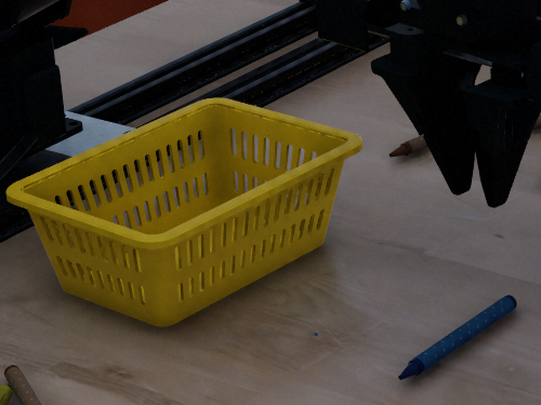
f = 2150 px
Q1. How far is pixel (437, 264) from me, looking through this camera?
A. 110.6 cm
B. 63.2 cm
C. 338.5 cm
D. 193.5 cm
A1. A

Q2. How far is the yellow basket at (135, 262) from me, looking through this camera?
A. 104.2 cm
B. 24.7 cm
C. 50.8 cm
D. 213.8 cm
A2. A

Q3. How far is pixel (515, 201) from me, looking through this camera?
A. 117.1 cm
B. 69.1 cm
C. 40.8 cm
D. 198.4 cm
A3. A

